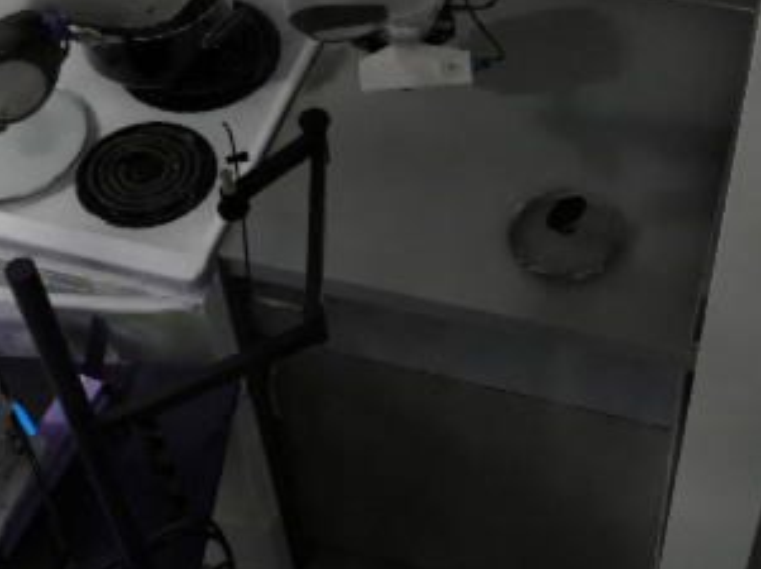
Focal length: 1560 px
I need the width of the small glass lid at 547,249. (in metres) 0.15
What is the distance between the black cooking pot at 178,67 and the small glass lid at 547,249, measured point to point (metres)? 0.59
